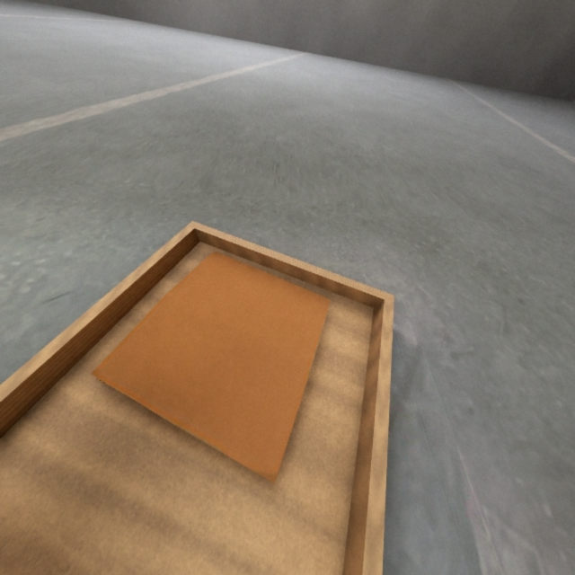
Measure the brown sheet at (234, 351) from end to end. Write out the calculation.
True span ≈ 12.1 cm
Opposite edges: (155, 305), (303, 392)
Apparent span = √((303 - 155)² + (392 - 305)²) = 172 px
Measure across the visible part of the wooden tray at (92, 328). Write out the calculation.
True span ≈ 2.0 cm
Opposite edges: (80, 316), (102, 338)
Apparent span = √((102 - 80)² + (338 - 316)²) = 31 px
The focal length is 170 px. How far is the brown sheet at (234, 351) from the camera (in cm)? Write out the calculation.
Depth = focal length · true span / apparent span = 170 · 12.1 / 172 = 12.0 cm
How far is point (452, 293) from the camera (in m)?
0.189
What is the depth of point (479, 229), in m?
0.263
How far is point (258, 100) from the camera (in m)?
0.509
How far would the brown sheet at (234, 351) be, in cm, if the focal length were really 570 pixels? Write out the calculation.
Depth = focal length · true span / apparent span = 570 · 12.1 / 172 = 40.1 cm
